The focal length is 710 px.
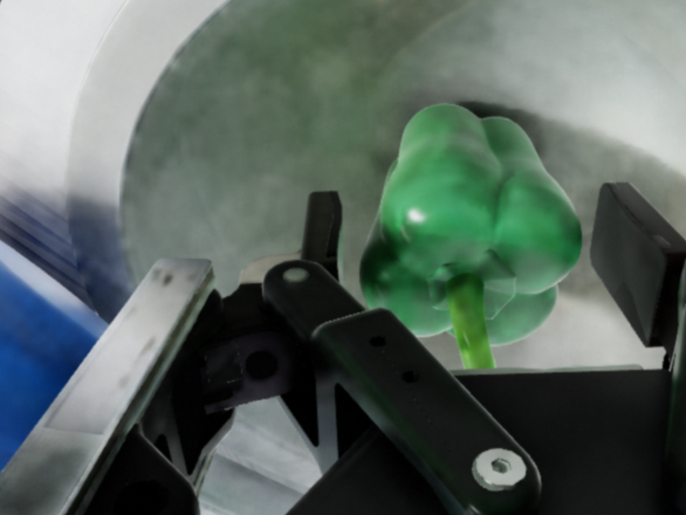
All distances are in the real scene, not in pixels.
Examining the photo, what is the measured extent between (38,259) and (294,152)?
0.07 meters

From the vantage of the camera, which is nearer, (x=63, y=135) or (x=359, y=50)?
(x=63, y=135)

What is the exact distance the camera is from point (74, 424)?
0.09m

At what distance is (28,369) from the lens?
0.12 m

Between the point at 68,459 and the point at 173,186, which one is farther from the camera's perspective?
the point at 173,186

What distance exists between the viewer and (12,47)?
0.423 ft

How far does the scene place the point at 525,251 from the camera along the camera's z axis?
14.2cm

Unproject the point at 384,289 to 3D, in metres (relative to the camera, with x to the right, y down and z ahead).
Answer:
(0.009, 0.007, 0.153)

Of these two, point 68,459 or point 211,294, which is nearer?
point 68,459

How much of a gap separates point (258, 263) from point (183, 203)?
41mm

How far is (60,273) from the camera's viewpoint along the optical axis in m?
0.16

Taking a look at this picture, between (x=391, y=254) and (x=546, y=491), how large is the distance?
3.04 inches

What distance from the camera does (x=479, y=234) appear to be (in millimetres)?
141

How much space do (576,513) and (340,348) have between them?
0.04 metres

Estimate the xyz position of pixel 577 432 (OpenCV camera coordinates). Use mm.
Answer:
(30, 22, 90)

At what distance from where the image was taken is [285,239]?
19.8 centimetres

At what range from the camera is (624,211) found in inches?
5.88
